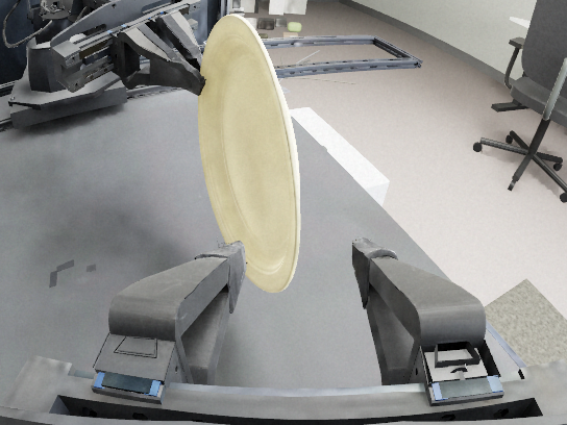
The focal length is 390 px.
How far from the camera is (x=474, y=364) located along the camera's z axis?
0.281ft

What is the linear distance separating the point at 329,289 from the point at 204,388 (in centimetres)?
26.6

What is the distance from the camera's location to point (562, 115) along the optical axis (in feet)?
4.927

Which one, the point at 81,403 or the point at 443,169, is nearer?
the point at 81,403

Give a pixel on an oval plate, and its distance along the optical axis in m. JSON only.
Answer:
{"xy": [246, 171], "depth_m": 0.272}

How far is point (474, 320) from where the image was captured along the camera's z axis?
3.54 inches

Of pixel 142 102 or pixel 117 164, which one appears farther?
pixel 142 102

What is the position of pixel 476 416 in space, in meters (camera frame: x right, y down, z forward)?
(0.046, 0.050, 0.078)

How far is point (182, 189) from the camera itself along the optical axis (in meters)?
0.434

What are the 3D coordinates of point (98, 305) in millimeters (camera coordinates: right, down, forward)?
(-161, 79, 308)

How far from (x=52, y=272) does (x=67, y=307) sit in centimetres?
4.8

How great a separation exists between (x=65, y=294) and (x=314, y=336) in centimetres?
22.3

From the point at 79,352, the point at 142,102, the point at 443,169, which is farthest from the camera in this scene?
the point at 443,169

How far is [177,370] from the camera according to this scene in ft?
0.312

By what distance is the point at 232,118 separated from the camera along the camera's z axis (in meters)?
0.276

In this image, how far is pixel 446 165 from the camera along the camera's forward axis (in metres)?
1.917

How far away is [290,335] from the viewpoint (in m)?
0.305

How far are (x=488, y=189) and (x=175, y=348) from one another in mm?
2005
